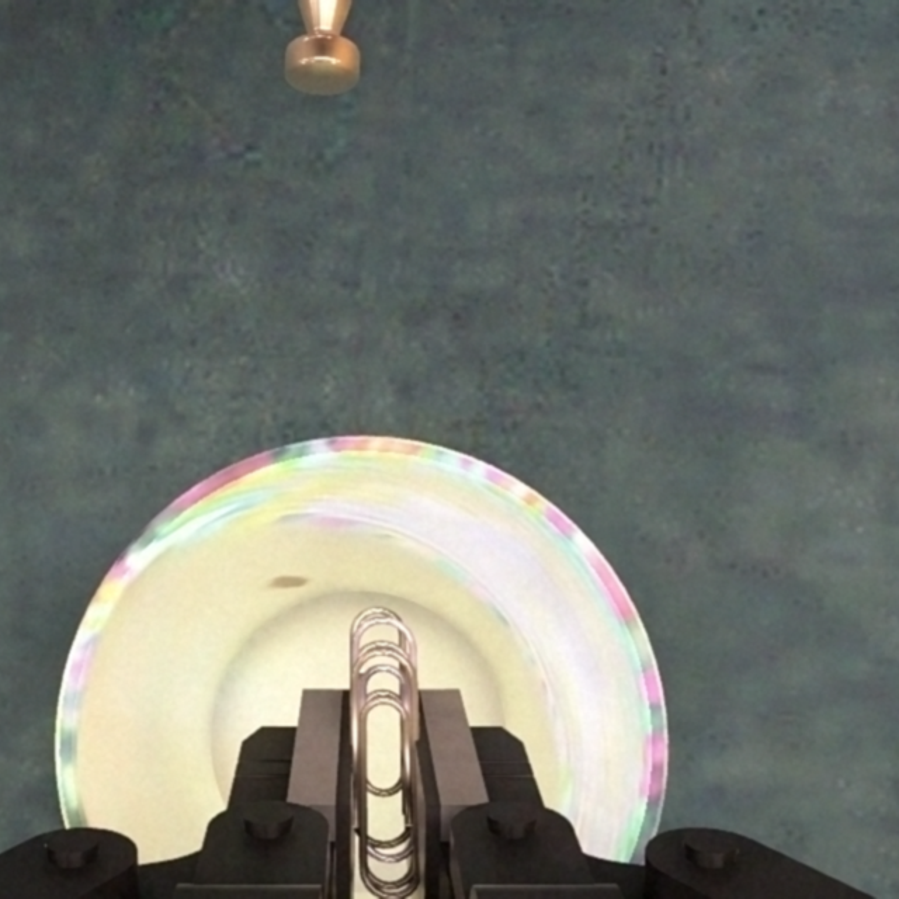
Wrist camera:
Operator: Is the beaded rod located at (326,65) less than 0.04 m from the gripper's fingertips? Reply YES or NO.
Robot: NO
